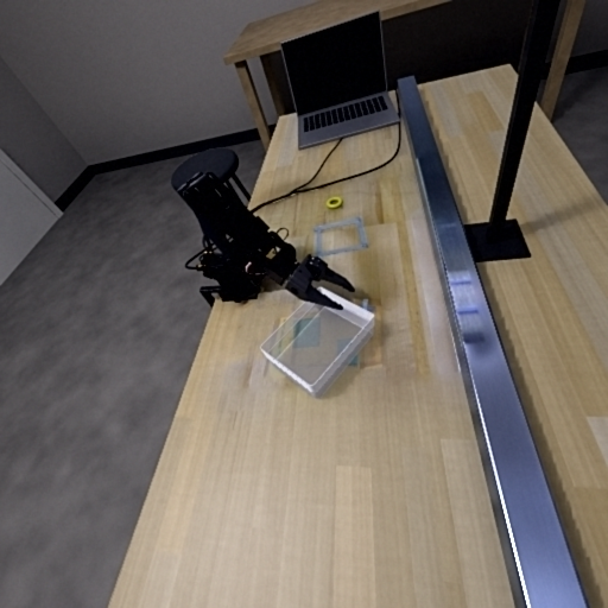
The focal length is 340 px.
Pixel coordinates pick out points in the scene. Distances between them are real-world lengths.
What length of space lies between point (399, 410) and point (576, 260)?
0.388 m

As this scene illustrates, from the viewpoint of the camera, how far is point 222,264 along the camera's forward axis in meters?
0.664

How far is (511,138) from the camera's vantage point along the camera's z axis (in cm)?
46.4

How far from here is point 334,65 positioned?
1.054 m

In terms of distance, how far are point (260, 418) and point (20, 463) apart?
1.706m

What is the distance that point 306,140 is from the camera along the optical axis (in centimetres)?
102.6

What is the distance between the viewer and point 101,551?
1.226m

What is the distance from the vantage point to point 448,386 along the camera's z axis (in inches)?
18.86

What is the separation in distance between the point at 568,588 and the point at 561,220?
0.560 metres

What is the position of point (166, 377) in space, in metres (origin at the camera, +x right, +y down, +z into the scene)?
(-0.671, 0.357, 1.644)

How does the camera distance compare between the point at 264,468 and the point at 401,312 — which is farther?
the point at 401,312

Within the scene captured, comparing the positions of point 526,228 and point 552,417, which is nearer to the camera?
point 552,417

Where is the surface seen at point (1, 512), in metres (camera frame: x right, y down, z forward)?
(-1.282, 0.884, 1.425)

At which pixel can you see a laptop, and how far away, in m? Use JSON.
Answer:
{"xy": [334, 55], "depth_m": 1.038}

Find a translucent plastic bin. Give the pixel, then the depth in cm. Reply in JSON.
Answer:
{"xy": [322, 343], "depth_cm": 57.5}

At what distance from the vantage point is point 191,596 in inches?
15.93

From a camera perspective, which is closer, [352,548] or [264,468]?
[352,548]

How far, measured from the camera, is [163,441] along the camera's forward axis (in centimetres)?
143.6

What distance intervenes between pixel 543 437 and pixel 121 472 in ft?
5.044
